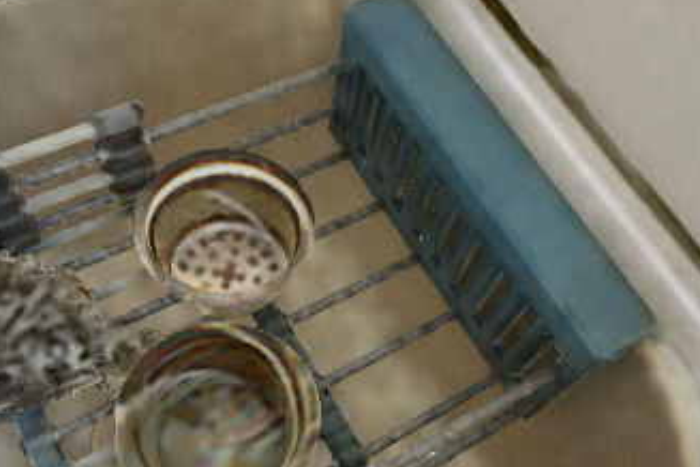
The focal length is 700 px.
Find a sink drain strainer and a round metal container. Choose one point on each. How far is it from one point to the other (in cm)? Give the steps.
Sink drain strainer: pixel (172, 249), depth ≈ 33.9 cm
Round metal container: pixel (227, 395), depth ≈ 31.7 cm
Offset across the image ≈ 7.5 cm
Depth offset = 33.9 - 31.7 = 2.2 cm
Distance = √(offset across the image² + depth offset²) = √(7.5² + 2.2²) = 7.8 cm
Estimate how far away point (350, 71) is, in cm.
34.4
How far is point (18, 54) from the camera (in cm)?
32.7
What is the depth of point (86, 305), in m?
0.301
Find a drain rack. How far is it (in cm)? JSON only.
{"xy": [435, 80], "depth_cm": 30.9}
